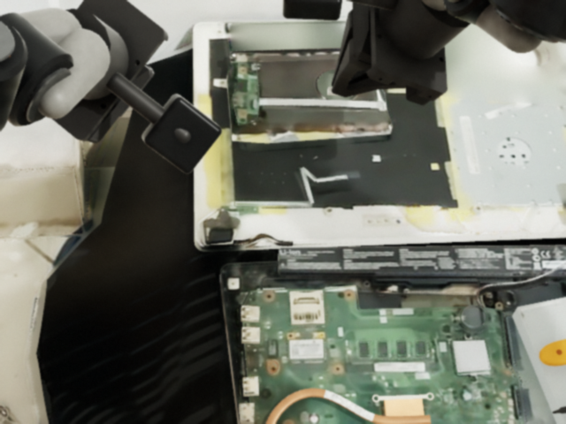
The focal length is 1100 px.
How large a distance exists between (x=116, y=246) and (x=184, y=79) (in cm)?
17.7

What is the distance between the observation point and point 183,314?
91.2 centimetres

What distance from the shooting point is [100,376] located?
999 millimetres

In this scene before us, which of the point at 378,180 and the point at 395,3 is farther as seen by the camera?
the point at 378,180

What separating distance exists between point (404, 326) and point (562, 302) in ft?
0.416

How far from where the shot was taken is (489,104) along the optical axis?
0.981 metres

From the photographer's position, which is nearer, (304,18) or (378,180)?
(304,18)

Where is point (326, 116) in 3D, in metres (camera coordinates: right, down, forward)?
(0.038, -0.083, 0.950)

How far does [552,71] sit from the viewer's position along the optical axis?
1007mm

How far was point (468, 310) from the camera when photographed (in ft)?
2.825

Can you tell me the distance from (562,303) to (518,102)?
0.210 metres

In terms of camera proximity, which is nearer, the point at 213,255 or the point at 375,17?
the point at 375,17

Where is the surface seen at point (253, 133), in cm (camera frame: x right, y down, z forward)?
(-2.5, -6.7, 93.5)

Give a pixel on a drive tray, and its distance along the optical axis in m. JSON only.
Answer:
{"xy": [291, 96], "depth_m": 0.959}

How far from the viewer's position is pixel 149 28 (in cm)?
79.6

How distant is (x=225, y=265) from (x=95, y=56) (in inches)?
8.53

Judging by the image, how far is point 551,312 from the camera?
0.856 meters

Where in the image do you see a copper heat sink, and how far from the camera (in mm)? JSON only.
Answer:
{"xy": [395, 405], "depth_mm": 819}

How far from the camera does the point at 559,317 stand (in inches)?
33.65
